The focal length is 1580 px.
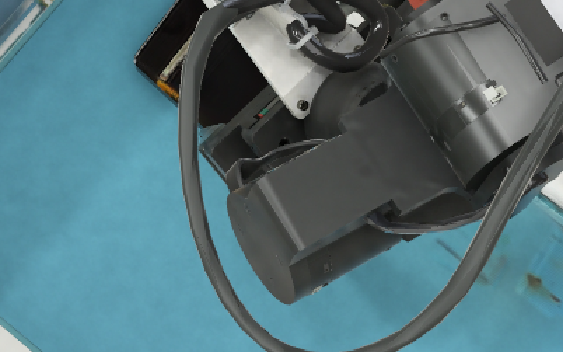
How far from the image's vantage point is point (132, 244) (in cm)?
89.6

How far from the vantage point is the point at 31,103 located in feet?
3.013

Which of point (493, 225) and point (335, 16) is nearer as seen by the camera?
point (493, 225)

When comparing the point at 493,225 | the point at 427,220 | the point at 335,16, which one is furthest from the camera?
the point at 335,16

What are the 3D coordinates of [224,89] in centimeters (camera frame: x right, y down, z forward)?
(-3.3, -5.0, 90.8)

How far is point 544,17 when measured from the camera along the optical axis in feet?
2.085

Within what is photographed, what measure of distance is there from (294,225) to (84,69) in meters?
0.297

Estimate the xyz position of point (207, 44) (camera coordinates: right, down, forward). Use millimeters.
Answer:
(-33, -60, 720)

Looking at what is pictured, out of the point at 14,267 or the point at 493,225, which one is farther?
the point at 14,267

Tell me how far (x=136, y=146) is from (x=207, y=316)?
0.352ft

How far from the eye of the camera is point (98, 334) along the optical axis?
88.4cm

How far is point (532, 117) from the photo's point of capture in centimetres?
63.1

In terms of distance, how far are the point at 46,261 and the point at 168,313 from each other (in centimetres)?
7.5

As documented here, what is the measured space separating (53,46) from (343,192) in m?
0.311

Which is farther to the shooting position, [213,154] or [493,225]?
[213,154]

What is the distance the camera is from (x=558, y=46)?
0.633 metres

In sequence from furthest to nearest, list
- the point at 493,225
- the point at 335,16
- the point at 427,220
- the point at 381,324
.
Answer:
the point at 381,324, the point at 335,16, the point at 427,220, the point at 493,225

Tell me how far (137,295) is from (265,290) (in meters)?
0.072

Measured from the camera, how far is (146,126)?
0.914 m

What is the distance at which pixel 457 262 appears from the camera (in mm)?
891

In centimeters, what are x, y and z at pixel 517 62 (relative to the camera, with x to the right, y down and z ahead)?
(9.5, -4.6, 63.6)

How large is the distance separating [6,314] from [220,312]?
0.120 metres

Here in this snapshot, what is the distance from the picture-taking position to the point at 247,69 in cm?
91.0
